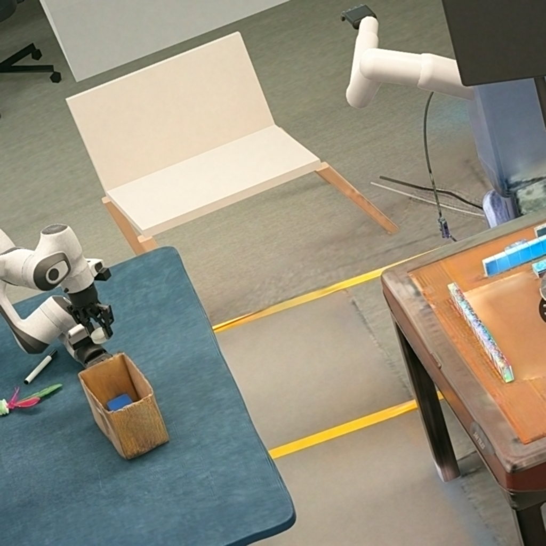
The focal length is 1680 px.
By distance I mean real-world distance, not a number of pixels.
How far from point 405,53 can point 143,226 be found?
1555 mm

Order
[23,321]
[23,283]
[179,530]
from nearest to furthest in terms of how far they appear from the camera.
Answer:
[179,530] → [23,283] → [23,321]

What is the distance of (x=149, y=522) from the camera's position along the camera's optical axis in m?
4.071

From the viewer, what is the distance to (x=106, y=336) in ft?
14.530

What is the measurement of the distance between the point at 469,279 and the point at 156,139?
195.2cm

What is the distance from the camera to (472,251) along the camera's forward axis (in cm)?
465.1

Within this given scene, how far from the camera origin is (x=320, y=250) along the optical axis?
20.702 feet

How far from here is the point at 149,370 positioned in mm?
4610

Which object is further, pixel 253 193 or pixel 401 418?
pixel 253 193

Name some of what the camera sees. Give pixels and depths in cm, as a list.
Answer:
- brown cardboard box (113, 379): 444.6 cm
- feathered shuttlecock (35, 397): 459.8 cm

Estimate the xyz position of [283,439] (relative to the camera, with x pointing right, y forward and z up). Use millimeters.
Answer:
(35, 5429, -537)

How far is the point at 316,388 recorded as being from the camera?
560.5 cm

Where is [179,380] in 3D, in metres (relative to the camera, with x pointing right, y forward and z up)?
(-0.252, 4.530, -0.290)

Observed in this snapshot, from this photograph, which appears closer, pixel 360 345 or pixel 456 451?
pixel 456 451

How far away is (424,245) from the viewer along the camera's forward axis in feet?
20.151

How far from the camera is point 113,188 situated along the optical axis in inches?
243.53

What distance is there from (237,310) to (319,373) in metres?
0.578

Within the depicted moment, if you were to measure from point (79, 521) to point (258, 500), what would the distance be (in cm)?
46.8
